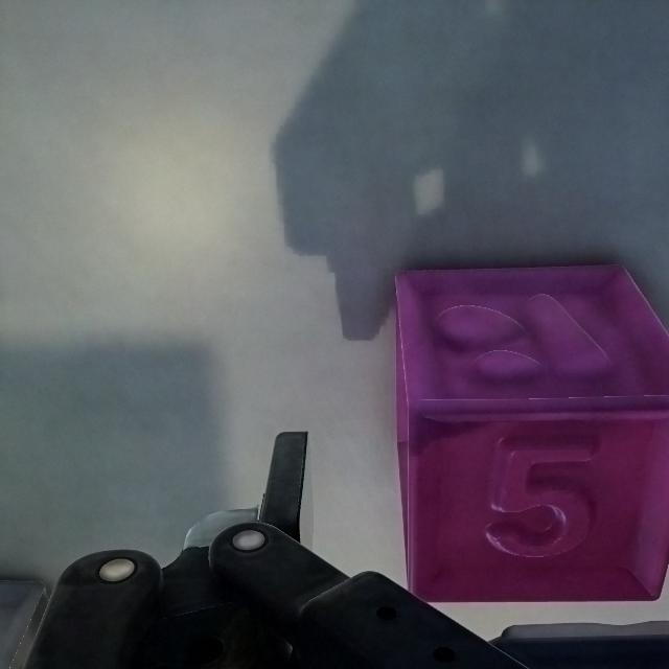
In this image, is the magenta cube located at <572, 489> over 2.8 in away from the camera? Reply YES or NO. YES
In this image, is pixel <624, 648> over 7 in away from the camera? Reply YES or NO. NO
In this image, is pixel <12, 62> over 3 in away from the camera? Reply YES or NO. YES
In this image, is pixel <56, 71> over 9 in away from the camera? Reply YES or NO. NO
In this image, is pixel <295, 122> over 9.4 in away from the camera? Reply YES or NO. NO
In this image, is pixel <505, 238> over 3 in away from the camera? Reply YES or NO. YES
